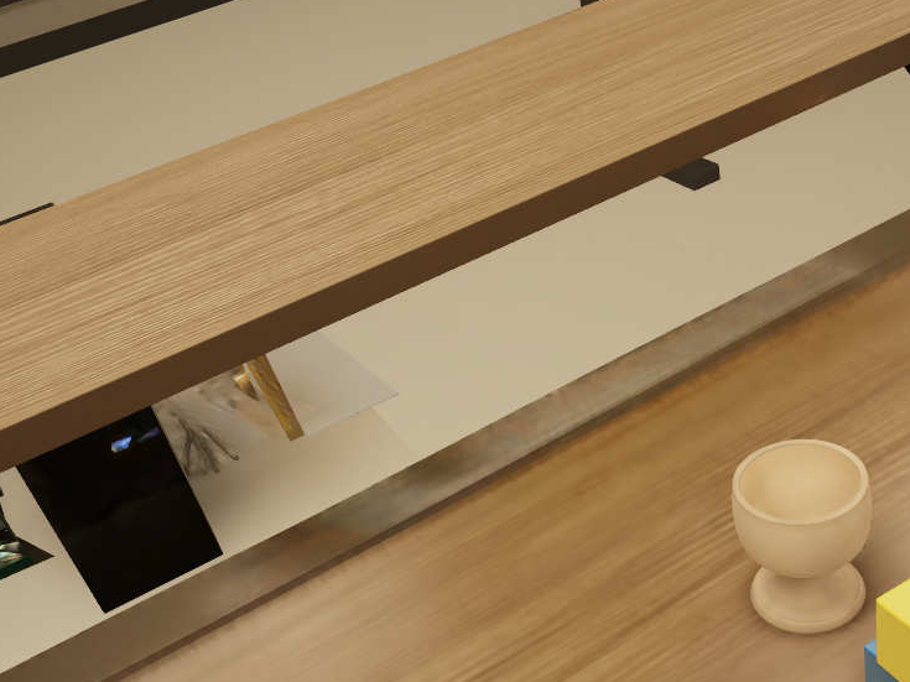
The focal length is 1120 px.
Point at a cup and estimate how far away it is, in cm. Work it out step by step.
Position in the image: (783, 492)
Opposite edges: (801, 439), (801, 633)
Span in pixels = 633 - 439 = 194 px
Physical span ~ 7.2 cm
Depth = focal length * physical span / span in pixels = 1120 * 7.2 / 194 = 41.6 cm
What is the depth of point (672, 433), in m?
0.53
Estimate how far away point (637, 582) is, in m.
0.46
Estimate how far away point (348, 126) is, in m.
0.56
